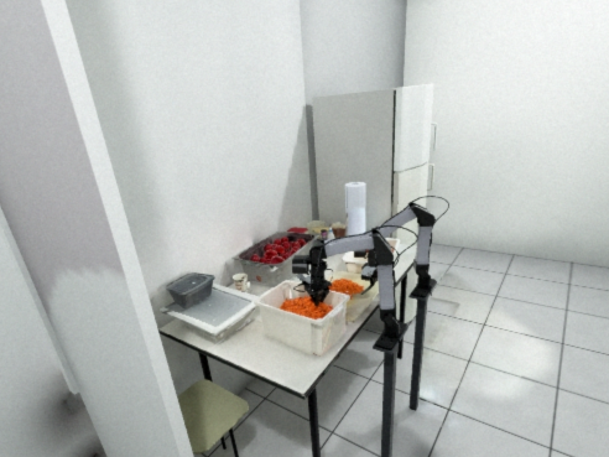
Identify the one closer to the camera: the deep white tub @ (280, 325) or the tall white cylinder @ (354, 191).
deep white tub

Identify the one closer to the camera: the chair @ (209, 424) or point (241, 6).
chair @ (209, 424)

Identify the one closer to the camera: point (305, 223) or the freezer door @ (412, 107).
freezer door @ (412, 107)

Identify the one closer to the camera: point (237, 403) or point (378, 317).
point (237, 403)

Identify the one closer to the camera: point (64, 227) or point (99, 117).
point (64, 227)

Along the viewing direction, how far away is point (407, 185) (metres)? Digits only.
2.49

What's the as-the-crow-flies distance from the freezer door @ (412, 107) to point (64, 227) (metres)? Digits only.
2.07

